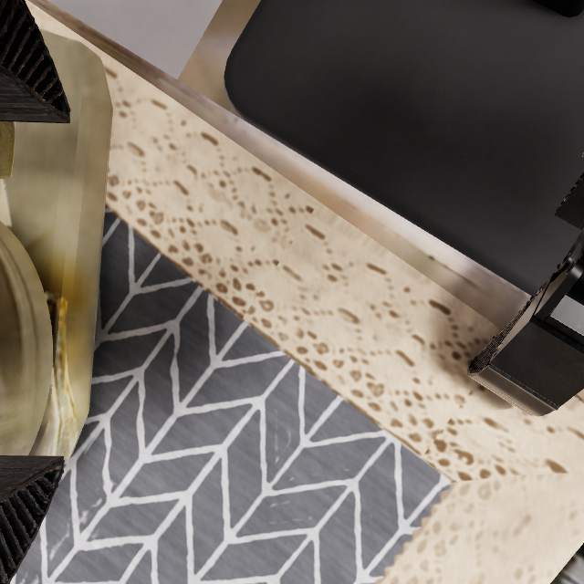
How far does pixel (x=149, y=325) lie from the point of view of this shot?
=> 28.6 centimetres
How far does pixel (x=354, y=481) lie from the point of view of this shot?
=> 26.3 centimetres
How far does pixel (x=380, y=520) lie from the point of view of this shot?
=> 26.0 centimetres
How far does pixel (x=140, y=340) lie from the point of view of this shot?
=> 28.7 centimetres
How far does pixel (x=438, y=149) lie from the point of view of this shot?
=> 72.9 centimetres
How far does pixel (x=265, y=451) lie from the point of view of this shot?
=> 27.3 centimetres
